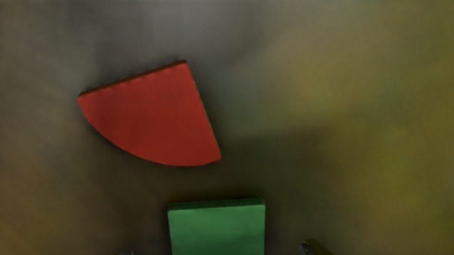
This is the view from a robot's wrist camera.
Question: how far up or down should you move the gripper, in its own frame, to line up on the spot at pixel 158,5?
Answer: Up by 6.2 cm

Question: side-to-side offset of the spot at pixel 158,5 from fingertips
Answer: Left by 1.0 cm

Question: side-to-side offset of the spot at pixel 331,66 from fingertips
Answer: Right by 2.7 cm

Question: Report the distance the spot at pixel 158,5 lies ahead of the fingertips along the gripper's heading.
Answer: ~1.0 cm

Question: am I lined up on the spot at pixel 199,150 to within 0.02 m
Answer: No

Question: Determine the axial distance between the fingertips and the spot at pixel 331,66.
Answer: ~1.0 cm

